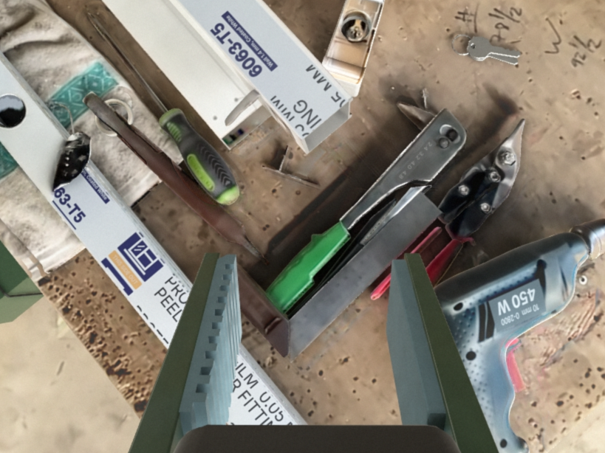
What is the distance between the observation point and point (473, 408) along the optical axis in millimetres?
91

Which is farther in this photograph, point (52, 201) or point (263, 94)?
point (52, 201)

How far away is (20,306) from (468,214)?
112.7 cm

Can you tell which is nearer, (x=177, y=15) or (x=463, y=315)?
(x=463, y=315)

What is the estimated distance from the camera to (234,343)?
5.08 inches

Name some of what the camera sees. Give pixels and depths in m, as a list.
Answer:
- red handled tin snips [501,164]: 0.540 m
- green gray handled screwdriver [220,181]: 0.534 m
- brown file [211,209]: 0.558 m
- try square [361,269]: 0.532 m

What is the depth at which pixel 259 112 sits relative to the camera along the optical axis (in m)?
0.572

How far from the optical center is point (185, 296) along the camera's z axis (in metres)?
0.509

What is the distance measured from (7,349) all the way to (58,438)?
0.255 metres

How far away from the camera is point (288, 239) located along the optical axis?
562 mm

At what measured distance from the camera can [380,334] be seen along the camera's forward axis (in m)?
0.551

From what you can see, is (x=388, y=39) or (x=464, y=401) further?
(x=388, y=39)

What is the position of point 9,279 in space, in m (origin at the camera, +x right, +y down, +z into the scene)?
(-0.608, 0.109, 1.168)

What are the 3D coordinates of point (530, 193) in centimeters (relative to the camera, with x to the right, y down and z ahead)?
(23.0, -3.3, 55.8)

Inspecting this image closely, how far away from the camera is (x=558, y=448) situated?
4.395 feet

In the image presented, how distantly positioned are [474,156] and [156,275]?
1.095ft

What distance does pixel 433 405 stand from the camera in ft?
0.305

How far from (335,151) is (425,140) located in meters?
0.091
